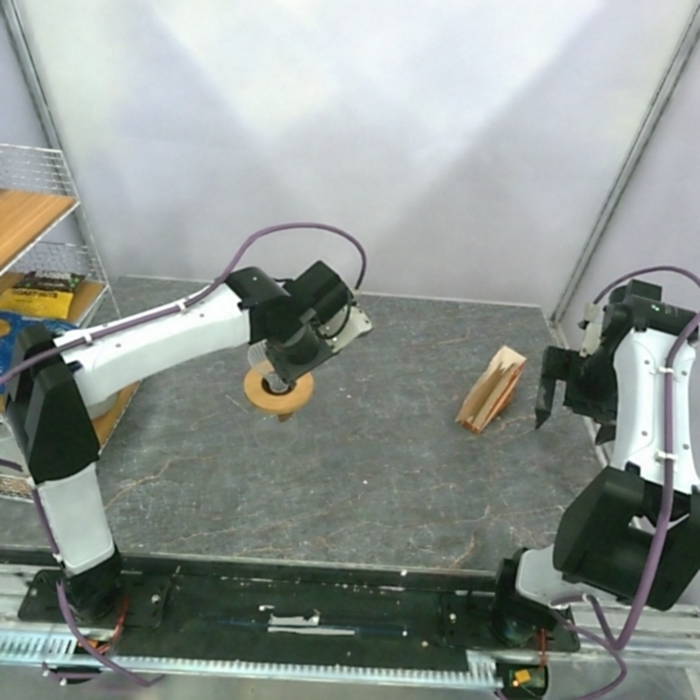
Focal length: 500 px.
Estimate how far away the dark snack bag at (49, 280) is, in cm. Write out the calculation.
Real size ≈ 10.2 cm
Edge pixels: (20, 278), (80, 283)
Size in the image = √((80 - 20)² + (283 - 278)²) = 60 px
Depth = focal length · real size / size in the image = 500 · 10.2 / 60 = 85.0 cm
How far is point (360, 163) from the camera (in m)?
1.087
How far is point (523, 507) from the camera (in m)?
0.903
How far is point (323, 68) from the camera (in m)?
0.959
